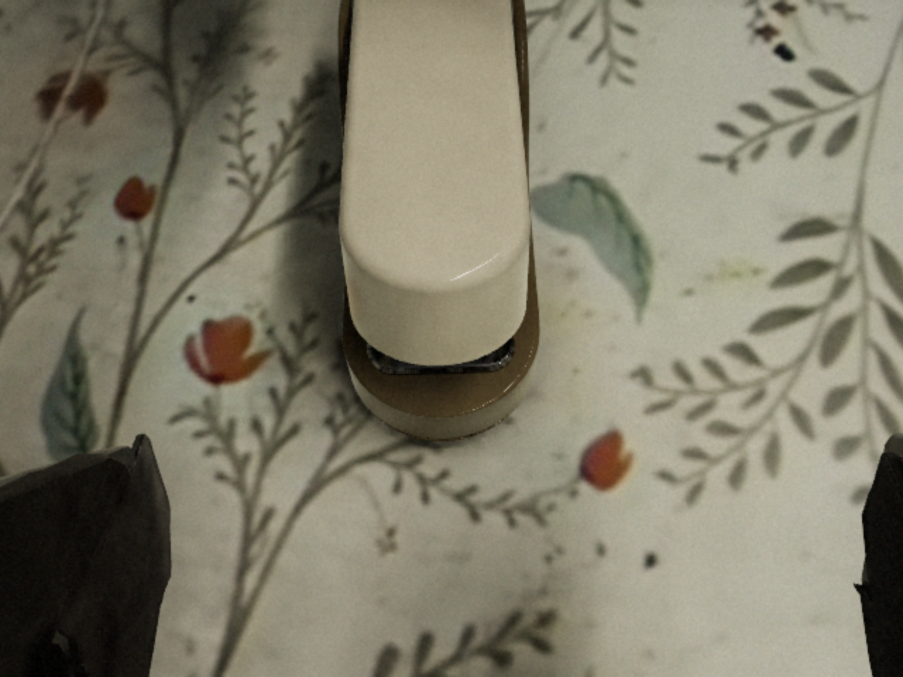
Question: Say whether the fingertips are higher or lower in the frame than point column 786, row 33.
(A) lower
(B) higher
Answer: A

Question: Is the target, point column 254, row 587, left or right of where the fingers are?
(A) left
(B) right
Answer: A

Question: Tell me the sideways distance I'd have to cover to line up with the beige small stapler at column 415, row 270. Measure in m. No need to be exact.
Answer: Left by 0.01m

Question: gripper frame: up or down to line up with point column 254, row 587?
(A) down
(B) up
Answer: A

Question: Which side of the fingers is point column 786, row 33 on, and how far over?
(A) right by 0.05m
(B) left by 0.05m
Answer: A

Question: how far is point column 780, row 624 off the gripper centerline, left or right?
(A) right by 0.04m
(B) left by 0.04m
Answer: A

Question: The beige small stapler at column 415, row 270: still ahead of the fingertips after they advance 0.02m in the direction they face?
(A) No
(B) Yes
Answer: B

